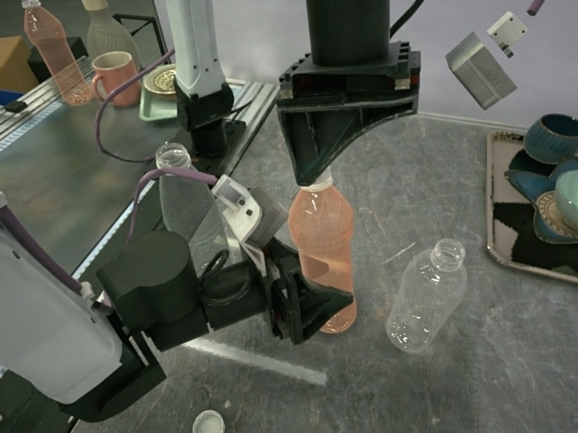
Query: which one closer to camera, the clear empty bottle @ (442, 275) or the orange bottle @ (53, 33)?
Result: the clear empty bottle
Query: Which object lies further away from the lens, the surface at (390, 201) or the surface at (366, 33)?
Result: the surface at (390, 201)
Query: ok so the surface at (189, 380) and the surface at (2, 168), which one is further away from the camera in this shot
Result: the surface at (2, 168)
Query: Compute the norm of the vector from the surface at (348, 61) to the clear empty bottle @ (442, 275).
Result: 20.6 cm
Query: Find the distance between the surface at (223, 349) and the camera.
Result: 44.2 cm
Query: If I'm looking through this camera, how far away is the surface at (400, 216)?
Result: 57.7 cm
Query: So how far away from us is the surface at (348, 61) in this picture?
Result: 24.5 cm
